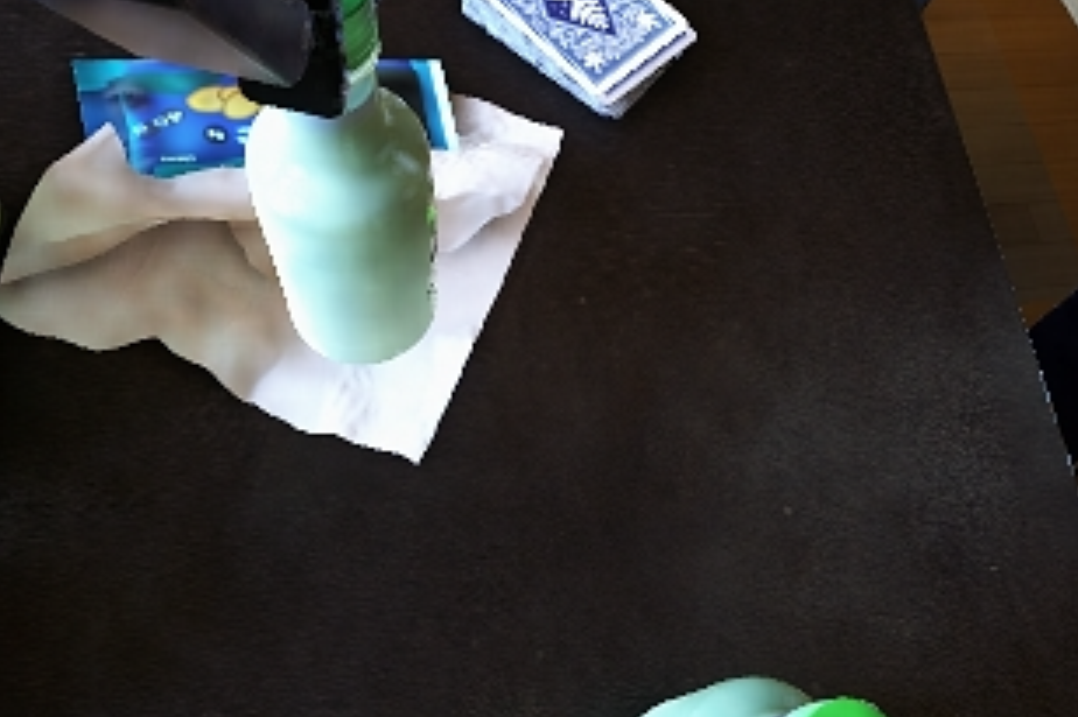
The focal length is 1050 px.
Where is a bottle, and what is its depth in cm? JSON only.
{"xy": [330, 236], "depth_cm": 26.7}
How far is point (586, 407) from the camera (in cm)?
41.8
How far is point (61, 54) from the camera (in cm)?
43.5
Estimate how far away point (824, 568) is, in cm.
41.0
